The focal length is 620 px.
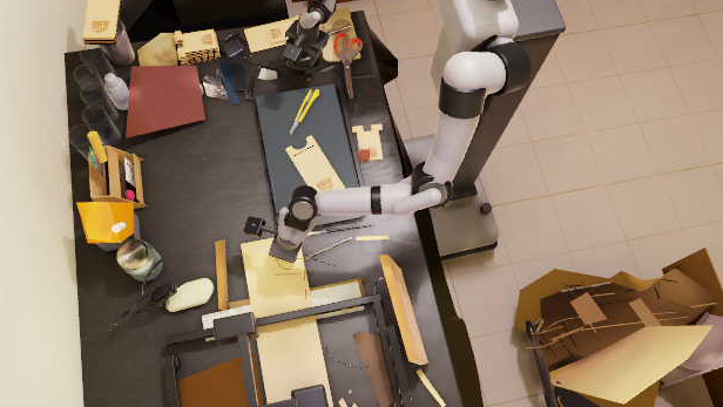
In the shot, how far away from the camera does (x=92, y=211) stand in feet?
4.776

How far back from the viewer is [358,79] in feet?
5.993

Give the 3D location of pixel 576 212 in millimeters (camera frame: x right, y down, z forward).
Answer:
(875, 38, 2505)

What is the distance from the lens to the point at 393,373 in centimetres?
149.0

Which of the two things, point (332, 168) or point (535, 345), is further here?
point (535, 345)

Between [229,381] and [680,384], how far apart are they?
1.708 meters

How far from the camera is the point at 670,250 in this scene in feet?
8.094

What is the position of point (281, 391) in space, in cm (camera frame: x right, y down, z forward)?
(-19.4, 45.3, 150.1)

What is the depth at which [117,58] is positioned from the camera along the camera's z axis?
175.3 cm

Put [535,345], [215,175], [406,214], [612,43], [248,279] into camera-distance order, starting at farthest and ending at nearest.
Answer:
[612,43], [535,345], [215,175], [248,279], [406,214]

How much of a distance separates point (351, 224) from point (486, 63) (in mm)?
665

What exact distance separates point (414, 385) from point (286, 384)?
314mm

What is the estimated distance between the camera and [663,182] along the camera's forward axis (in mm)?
2570

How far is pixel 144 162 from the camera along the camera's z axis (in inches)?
67.12

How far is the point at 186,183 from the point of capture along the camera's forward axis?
1689 millimetres

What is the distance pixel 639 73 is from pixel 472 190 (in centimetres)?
113.5

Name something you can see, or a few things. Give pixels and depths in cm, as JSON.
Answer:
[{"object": "closed laptop", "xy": [285, 109], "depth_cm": 174.2}, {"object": "reddish-brown sheet", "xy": [163, 93], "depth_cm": 174.0}, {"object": "wooden desk tidy", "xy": [114, 181], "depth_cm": 157.5}, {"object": "leaning wooden board", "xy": [398, 289], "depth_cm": 143.9}, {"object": "black laser engraver", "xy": [305, 400], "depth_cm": 141.7}]

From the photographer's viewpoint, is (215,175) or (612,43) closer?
(215,175)
